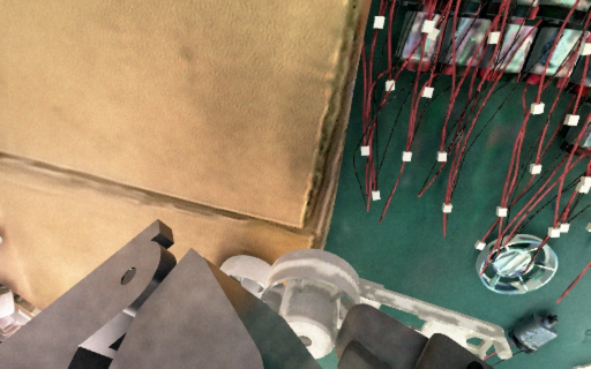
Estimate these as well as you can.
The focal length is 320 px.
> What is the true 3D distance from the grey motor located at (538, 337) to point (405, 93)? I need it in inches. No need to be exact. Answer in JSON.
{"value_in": 7}
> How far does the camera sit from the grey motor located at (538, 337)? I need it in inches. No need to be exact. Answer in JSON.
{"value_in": 8}
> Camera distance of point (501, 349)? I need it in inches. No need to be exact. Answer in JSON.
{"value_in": 5}
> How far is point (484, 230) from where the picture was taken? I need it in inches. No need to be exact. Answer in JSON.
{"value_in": 7}
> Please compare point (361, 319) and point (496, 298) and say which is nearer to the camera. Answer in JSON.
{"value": "point (361, 319)"}
